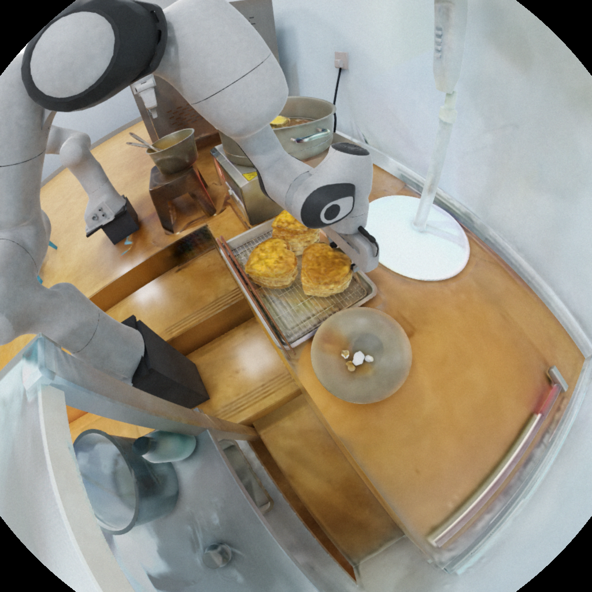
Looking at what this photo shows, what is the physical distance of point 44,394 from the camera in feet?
0.382

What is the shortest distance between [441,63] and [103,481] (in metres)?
1.097

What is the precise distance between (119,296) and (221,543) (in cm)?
91.9

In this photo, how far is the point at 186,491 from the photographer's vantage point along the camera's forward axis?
339 mm

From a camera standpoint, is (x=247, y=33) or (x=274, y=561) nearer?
(x=247, y=33)

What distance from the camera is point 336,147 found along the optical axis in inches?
14.75

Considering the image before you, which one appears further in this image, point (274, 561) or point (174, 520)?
point (174, 520)

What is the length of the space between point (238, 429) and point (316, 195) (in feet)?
1.879

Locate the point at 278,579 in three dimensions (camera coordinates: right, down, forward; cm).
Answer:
(-3.0, 48.6, 23.7)

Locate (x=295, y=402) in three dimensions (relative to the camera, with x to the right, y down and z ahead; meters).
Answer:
(-0.003, 0.360, 0.807)

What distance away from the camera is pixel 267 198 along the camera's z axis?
75.7cm

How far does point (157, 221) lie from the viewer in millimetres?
951

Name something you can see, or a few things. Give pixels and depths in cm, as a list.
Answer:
- heart cake [314,261]: 61.4 cm
- brown wooden chopsticks [253,299]: 62.2 cm
- steel batter bowl [176,158]: 70.8 cm
- white pedestal fan [405,244]: 70.1 cm
- small plate [362,348]: 56.5 cm

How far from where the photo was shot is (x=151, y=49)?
105 mm

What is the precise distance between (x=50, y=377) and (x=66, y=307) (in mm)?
249

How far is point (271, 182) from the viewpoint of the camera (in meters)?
0.427

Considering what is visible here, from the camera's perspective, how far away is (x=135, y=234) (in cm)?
92.6

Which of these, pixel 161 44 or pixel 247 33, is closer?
pixel 161 44
